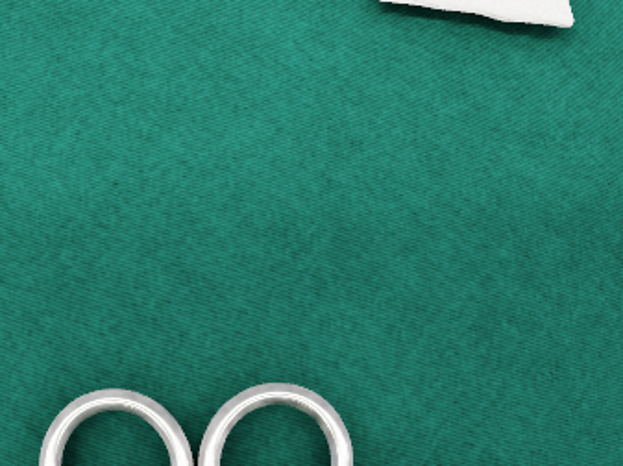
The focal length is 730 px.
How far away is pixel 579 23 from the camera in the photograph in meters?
0.171

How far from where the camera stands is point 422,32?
0.163 m

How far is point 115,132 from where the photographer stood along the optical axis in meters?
0.145

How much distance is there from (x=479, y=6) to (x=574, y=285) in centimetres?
6.5

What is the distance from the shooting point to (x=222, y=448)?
12.8 centimetres

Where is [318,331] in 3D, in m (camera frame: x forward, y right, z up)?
(0.138, 0.002, -0.019)

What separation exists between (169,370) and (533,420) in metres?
0.072

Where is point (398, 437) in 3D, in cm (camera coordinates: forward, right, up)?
(13.4, 1.7, -3.8)

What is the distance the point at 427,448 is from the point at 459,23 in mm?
95

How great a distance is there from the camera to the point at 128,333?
0.132 metres

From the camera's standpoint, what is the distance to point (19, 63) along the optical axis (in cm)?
14.7

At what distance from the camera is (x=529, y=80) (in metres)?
0.163

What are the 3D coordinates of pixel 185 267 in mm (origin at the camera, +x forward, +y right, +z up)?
(138, -24, -7)

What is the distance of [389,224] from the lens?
147 mm

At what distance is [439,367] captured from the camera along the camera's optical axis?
139 mm
